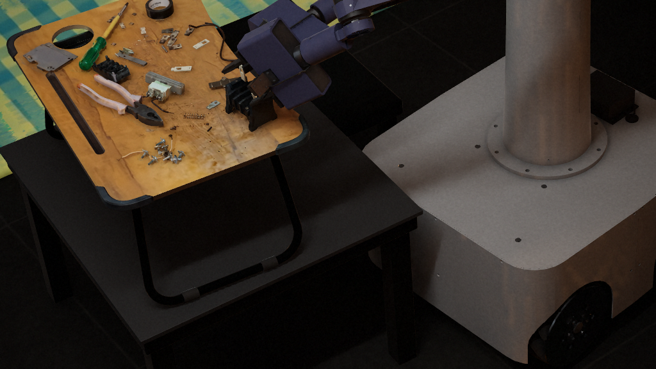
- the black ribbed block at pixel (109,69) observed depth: 309 centimetres.
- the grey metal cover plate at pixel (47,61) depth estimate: 315 centimetres.
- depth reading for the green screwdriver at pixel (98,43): 316 centimetres.
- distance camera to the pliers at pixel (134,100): 302 centimetres.
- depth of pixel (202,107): 301 centimetres.
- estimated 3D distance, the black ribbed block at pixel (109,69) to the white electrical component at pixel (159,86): 13 centimetres.
